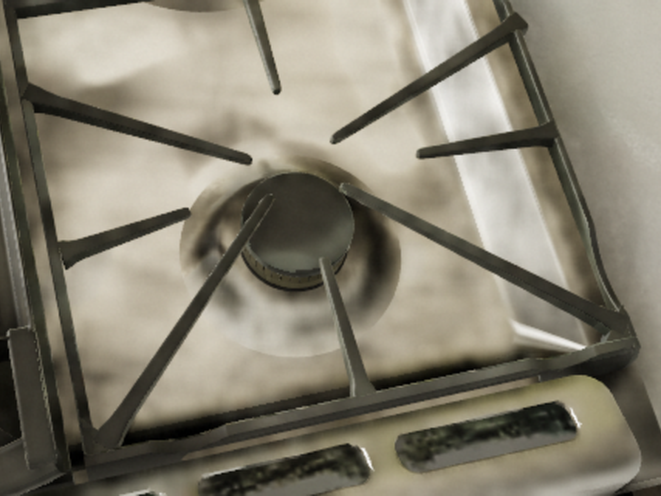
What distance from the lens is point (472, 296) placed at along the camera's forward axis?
0.681 m

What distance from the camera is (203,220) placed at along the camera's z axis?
0.678 meters

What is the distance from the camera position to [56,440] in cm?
54.4

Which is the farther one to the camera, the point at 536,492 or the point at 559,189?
the point at 559,189

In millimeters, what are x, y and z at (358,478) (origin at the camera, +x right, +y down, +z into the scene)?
(12, 100, 529)

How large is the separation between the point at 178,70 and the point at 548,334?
0.265 m

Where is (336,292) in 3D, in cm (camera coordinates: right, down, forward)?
(0.3, 2.1, 58.7)

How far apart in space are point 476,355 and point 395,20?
222 mm

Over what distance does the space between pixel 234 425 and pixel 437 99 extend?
0.264 metres

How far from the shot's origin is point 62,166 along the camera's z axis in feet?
2.252

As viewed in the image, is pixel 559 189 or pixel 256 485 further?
pixel 559 189

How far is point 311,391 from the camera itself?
64.2 centimetres

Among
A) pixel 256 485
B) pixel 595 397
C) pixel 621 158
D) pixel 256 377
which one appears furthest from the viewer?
pixel 621 158

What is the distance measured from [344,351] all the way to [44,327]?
14.0cm

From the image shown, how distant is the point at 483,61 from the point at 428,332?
160mm

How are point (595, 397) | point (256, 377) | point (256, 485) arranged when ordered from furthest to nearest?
point (256, 377)
point (595, 397)
point (256, 485)

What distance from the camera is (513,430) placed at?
1.817 ft

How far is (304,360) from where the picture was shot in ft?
2.145

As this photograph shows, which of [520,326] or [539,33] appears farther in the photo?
[539,33]

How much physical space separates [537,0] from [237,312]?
10.42 inches

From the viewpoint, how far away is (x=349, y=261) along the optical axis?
0.666 meters

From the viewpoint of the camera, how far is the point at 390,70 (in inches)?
29.12

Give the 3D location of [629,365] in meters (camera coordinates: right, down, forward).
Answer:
(0.152, 0.059, 0.618)
